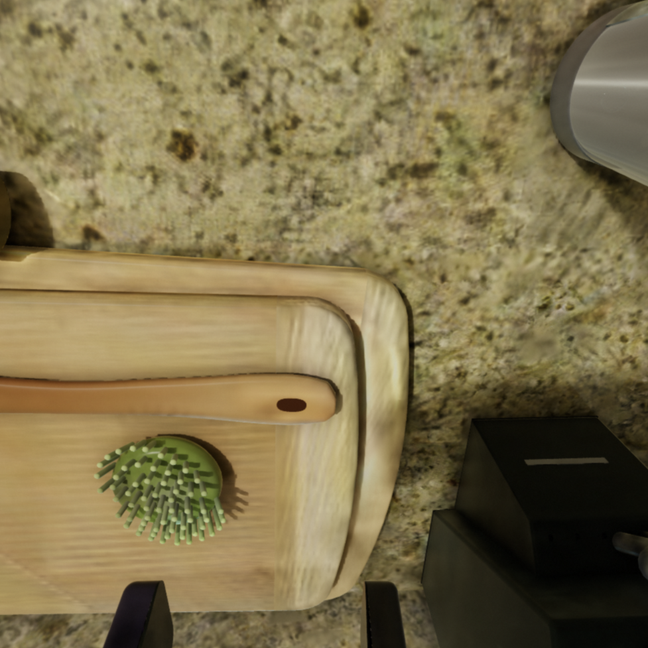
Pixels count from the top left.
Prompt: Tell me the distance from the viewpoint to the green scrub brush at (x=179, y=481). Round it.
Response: Maybe 28 cm.

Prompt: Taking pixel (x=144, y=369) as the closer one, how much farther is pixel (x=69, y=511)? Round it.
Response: 5 cm more distance.

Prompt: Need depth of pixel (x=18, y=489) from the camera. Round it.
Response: Roughly 32 cm.

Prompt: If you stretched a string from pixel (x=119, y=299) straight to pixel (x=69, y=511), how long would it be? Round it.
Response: Looks like 17 cm.

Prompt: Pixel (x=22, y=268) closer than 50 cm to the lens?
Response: Yep.

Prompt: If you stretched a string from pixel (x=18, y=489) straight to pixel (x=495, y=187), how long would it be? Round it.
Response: ~36 cm

